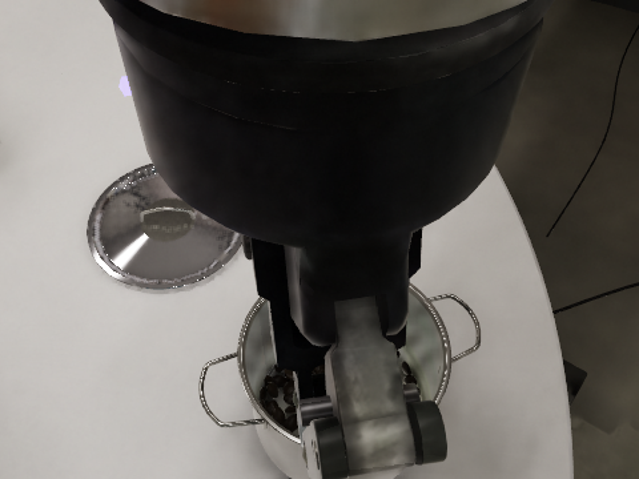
**How far away from the viewer does pixel column 583, row 310 sit?**
1259 millimetres

**Pixel column 583, row 362 is how far from the camera?**
1202 millimetres

**Measured from the camera, is pixel column 269, row 165 farther than pixel column 591, row 445?**
no

